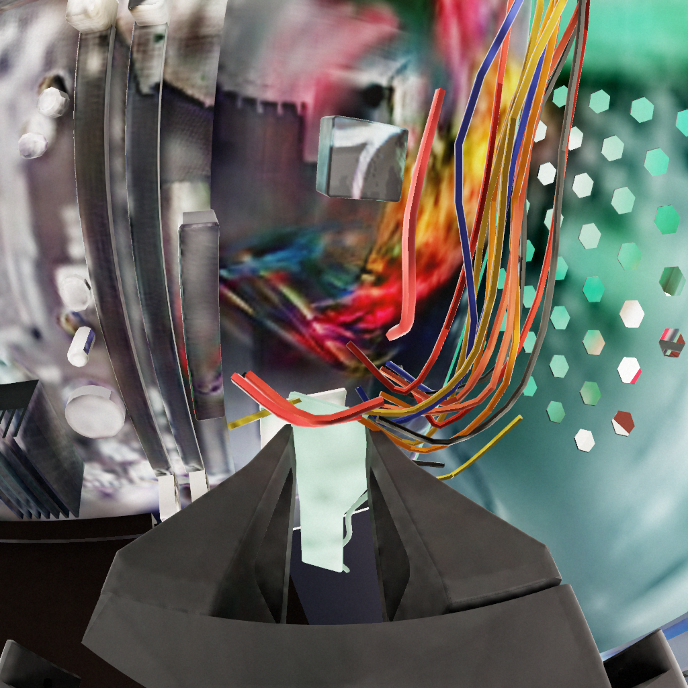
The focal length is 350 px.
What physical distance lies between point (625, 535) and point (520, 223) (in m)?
0.106

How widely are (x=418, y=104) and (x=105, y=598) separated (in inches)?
5.33

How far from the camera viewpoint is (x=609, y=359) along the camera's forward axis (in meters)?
0.085

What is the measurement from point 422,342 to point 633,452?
0.311 feet

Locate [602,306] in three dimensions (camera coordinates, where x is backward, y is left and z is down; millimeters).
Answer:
(-86, -80, -12)

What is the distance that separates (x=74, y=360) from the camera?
0.067m

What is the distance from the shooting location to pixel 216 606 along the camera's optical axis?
0.034 meters

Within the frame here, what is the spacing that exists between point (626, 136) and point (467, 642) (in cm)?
12.4

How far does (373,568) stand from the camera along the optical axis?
181 mm

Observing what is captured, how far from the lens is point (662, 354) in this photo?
6.8cm

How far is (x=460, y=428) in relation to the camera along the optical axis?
0.521ft

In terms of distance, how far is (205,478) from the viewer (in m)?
0.114

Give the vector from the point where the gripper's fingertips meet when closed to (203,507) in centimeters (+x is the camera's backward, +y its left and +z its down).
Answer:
(5.8, 2.2, -0.1)

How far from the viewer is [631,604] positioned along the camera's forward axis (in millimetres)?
66

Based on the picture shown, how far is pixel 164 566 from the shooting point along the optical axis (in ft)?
0.125

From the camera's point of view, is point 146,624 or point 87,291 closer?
point 146,624

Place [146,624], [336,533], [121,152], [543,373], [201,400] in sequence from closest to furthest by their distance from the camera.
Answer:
1. [146,624]
2. [121,152]
3. [201,400]
4. [543,373]
5. [336,533]

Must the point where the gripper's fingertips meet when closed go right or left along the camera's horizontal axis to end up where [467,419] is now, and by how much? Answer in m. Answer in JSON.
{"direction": "right", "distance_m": 0.063}

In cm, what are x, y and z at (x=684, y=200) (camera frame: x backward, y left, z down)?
(-5.3, -9.0, -3.8)

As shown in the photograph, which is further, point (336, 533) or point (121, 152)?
point (336, 533)

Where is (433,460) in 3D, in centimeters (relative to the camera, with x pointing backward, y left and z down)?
(-18.2, -5.0, 6.5)

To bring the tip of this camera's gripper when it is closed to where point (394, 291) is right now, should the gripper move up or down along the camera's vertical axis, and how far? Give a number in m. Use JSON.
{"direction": "up", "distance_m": 0.051}

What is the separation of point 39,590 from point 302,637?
14.5 centimetres

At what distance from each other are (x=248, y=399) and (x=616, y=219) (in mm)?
140

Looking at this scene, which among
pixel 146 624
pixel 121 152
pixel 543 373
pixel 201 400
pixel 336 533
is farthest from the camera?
pixel 336 533

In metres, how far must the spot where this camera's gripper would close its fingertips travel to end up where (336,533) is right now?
0.053
